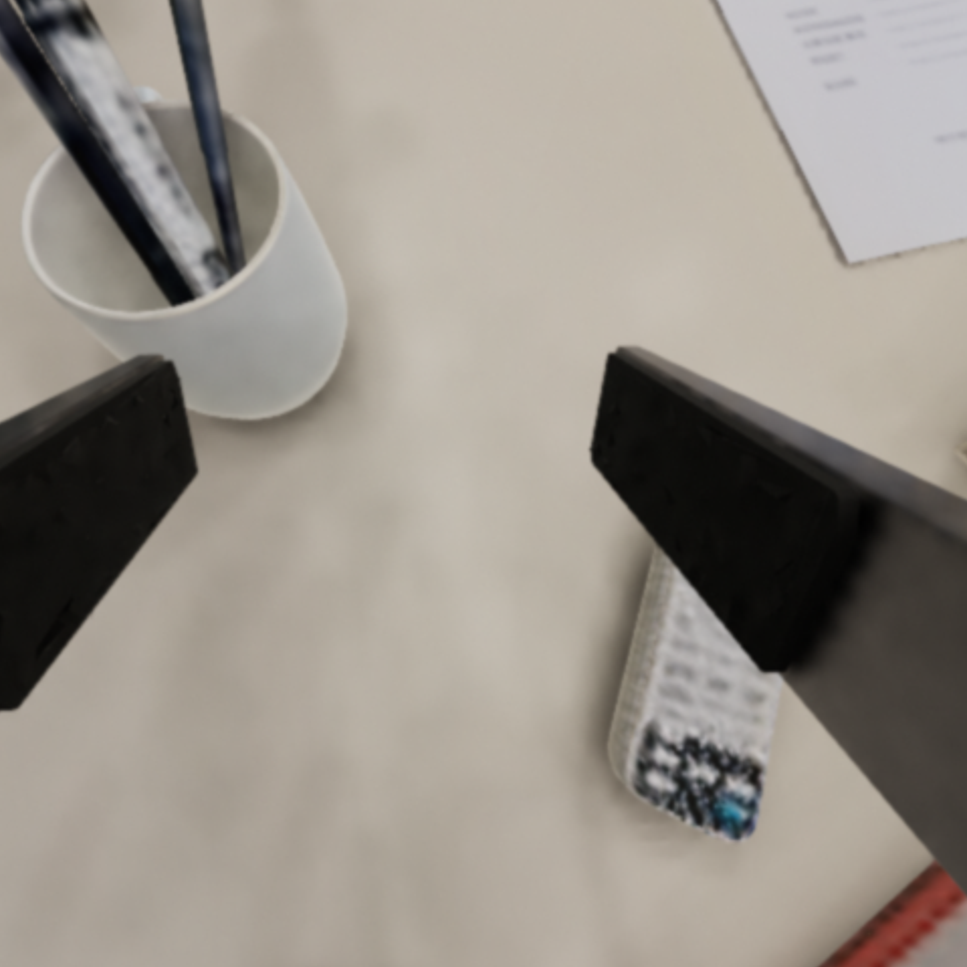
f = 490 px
<question>to reach the white paper sheet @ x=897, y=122 do the jaws go right? Reply YES or NO.</question>
<answer>YES</answer>
<question>Horizontal alignment with the thin dark pen @ x=182, y=3 requires moving which way, left or right?</question>
<answer>Pretty sure it's left.</answer>
<question>How far to go forward till I'm level with the pen @ x=112, y=116, in cm?</question>
<answer>Approx. 9.6 centimeters.</answer>
<question>For the pen @ x=112, y=116, what's the left/right correction for the gripper, in cm?</question>
<answer>Something like 8.3 centimeters left.</answer>
<question>Would a move to the left bring the gripper in line with the spot at pixel x=51, y=53? Reply YES or NO.</question>
<answer>YES</answer>
